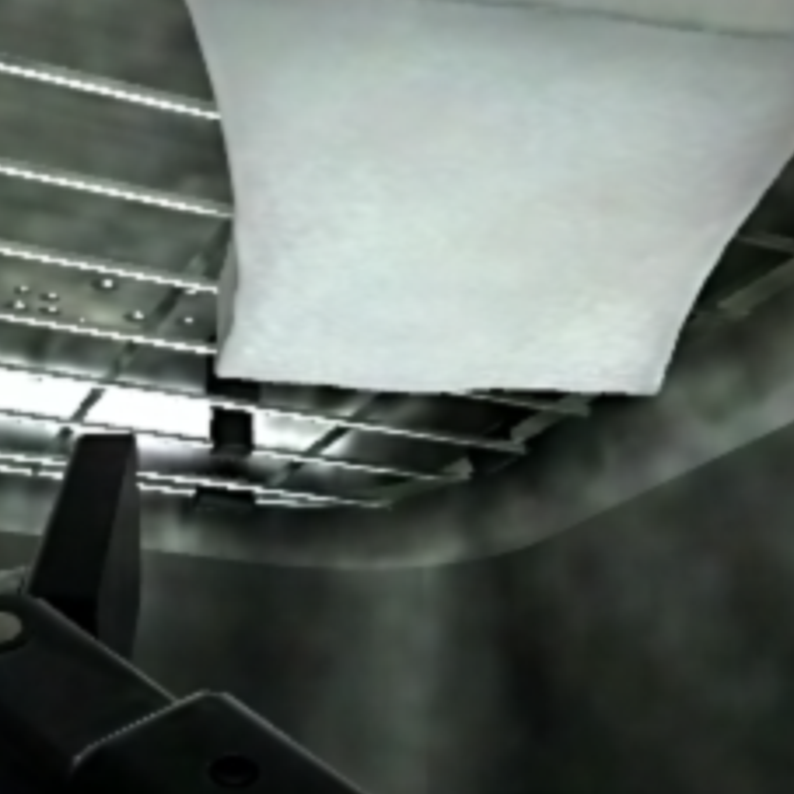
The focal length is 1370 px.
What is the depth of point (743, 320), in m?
0.26
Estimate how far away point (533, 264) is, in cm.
19.3
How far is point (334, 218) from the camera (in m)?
0.18
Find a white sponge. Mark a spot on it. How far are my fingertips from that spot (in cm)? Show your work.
Where the fingertips would meet: pixel (500, 468), depth ≈ 16.9 cm
White sponge: pixel (431, 148), depth ≈ 16.7 cm
Ahead = object depth - fingertip depth = 16.7 - 16.9 = -0.2 cm
Right of the fingertips ≈ -0.9 cm
Down from the fingertips ≈ -3.9 cm
Total distance = √(ahead² + right² + down²) = √((-0.2)² + (-0.9)² + (-3.9)²) = 4.0 cm
